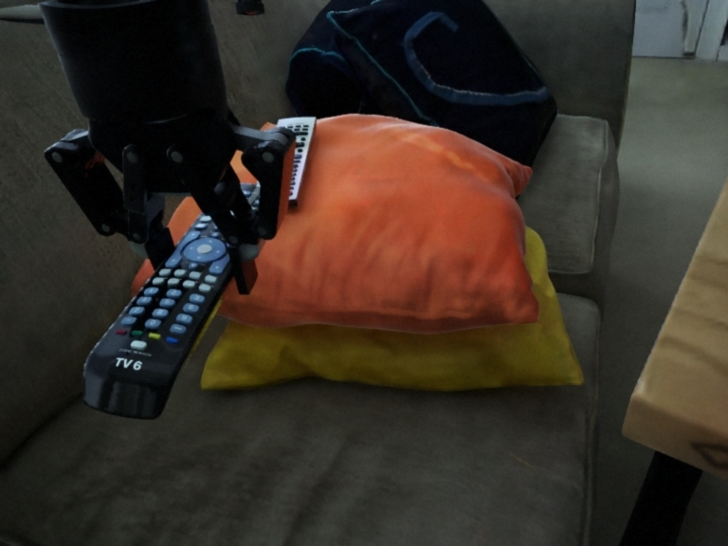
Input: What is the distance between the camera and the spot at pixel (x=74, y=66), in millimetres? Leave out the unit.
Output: 254
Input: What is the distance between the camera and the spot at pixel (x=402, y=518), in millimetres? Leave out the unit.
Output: 516
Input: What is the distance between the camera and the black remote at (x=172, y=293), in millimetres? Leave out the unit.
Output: 320
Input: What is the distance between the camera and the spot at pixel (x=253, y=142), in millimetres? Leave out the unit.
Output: 296
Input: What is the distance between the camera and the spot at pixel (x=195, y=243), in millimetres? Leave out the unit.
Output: 360
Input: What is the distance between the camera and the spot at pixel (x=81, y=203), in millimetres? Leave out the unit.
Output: 327
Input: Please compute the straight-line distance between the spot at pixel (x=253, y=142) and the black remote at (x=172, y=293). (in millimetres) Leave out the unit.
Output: 98
